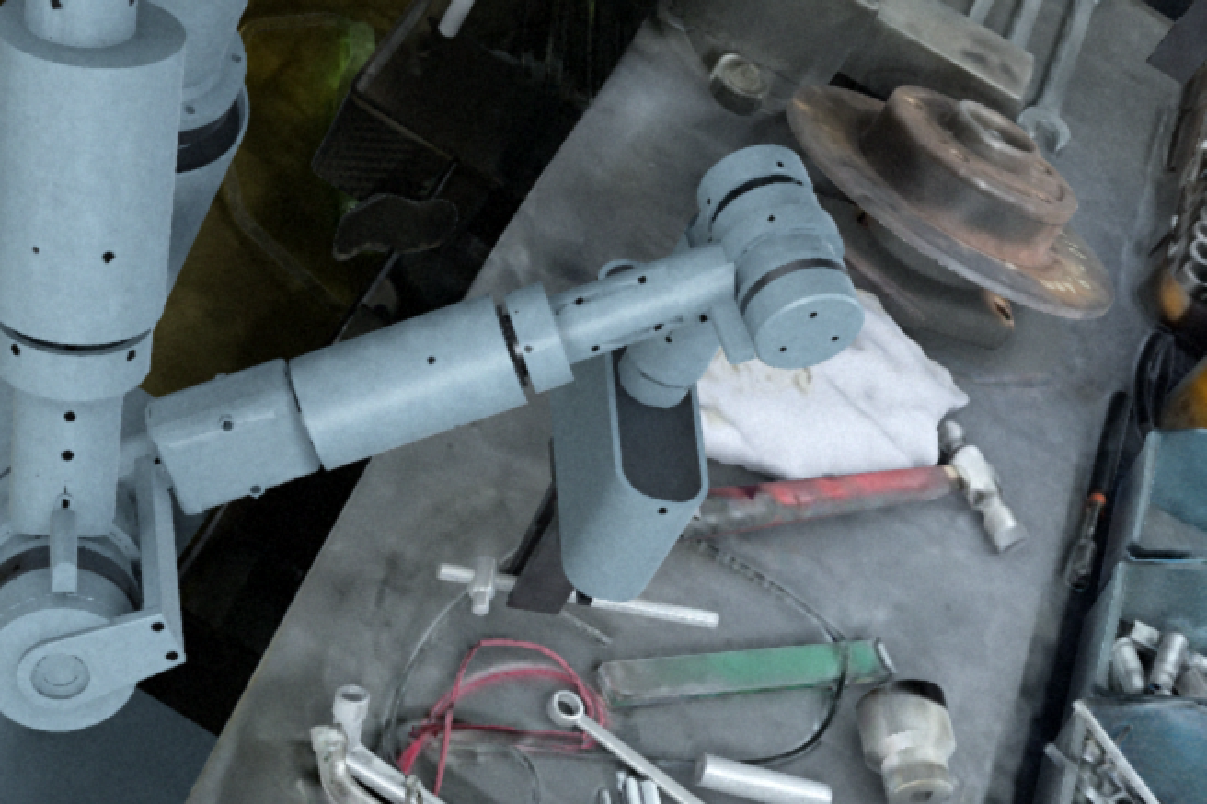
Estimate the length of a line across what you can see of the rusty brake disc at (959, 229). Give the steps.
True size ≈ 18.9 cm
Endpoints: (901, 86), (1006, 341)
Size in pixels = √((1006 − 901)² + (341 − 86)²) = 276 px
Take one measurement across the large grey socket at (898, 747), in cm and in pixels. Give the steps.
True size ≈ 5.3 cm
Endpoints: (865, 755), (954, 736)
Size in pixels = √((954 − 865)² + (755 − 736)²) = 91 px
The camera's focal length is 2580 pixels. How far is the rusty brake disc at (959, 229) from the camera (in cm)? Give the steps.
Depth = focal length × true size / size in pixels = 2580 × 18.9 / 276 = 176.7 cm
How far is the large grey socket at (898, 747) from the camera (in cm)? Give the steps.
Depth = focal length × true size / size in pixels = 2580 × 5.3 / 91 = 150.3 cm
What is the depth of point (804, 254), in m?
1.127
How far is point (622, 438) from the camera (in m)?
1.247
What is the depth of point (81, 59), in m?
0.963
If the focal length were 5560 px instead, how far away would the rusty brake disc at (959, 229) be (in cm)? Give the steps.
Depth = focal length × true size / size in pixels = 5560 × 18.9 / 276 = 380.7 cm
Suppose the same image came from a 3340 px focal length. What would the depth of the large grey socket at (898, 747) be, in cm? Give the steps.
Depth = focal length × true size / size in pixels = 3340 × 5.3 / 91 = 194.5 cm
